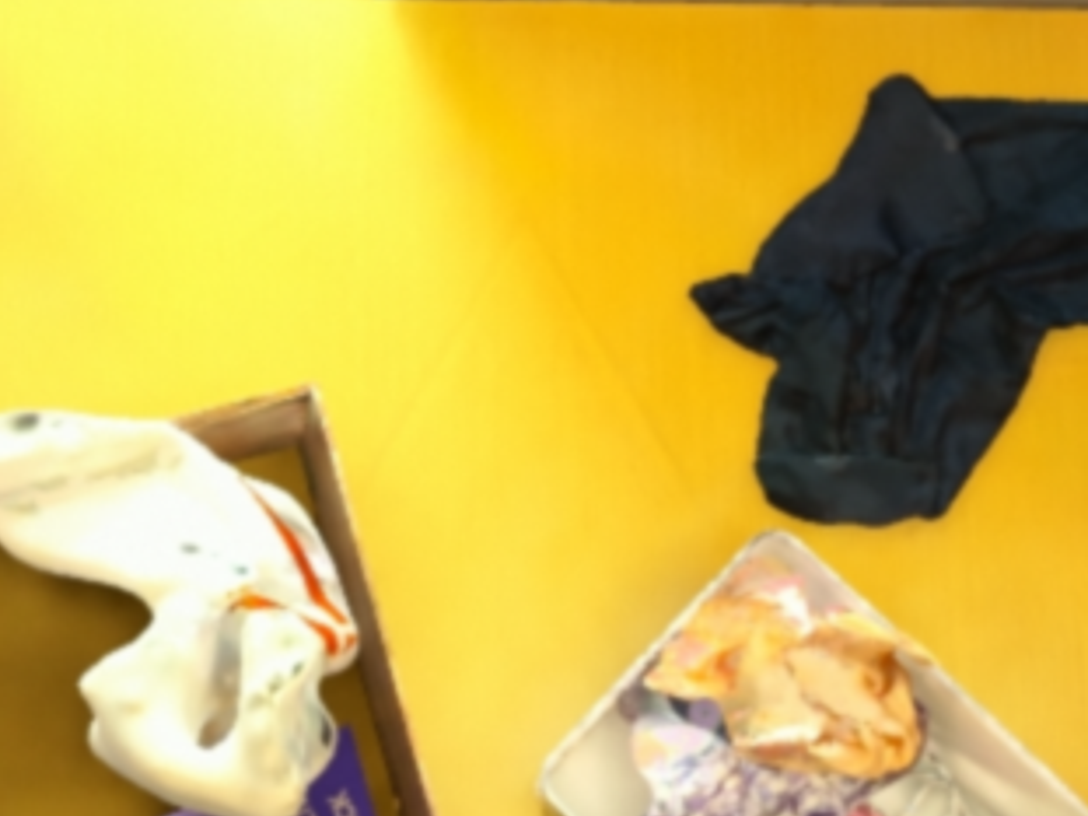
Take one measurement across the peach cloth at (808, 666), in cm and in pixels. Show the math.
Actual size ≈ 14.8 cm
Edges: (753, 762), (844, 606)
Size in the image = √((844 - 753)² + (762 - 606)²) = 181 px
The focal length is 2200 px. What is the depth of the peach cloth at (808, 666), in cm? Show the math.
Depth = focal length × actual size / size in the image = 2200 × 14.8 / 181 = 179.9 cm
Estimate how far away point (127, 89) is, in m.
2.01
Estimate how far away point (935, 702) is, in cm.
179.0
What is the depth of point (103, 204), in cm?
198.3
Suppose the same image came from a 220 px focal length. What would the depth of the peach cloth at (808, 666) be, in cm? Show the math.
Depth = focal length × actual size / size in the image = 220 × 14.8 / 181 = 18.0 cm
